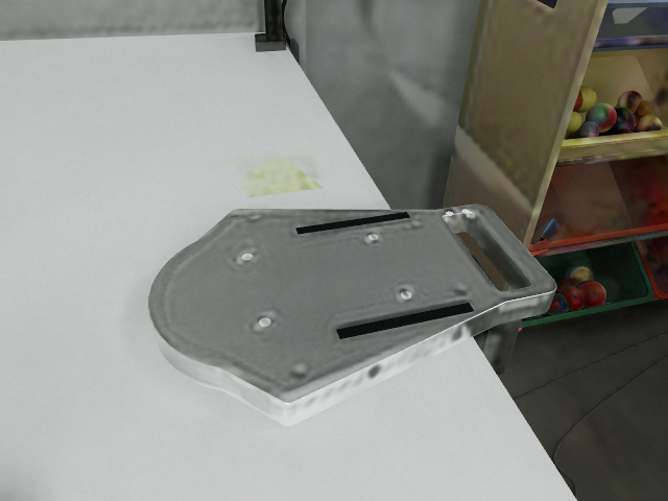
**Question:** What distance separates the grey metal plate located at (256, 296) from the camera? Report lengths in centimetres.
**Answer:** 37.1 centimetres.

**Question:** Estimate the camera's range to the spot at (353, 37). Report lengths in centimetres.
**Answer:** 104.1 centimetres.

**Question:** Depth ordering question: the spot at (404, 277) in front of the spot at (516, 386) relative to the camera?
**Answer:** Yes.

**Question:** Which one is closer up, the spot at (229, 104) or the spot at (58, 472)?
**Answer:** The spot at (58, 472).

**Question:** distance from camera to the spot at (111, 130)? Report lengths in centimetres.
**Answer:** 59.6 centimetres.

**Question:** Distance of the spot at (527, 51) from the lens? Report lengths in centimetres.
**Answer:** 80.8 centimetres.

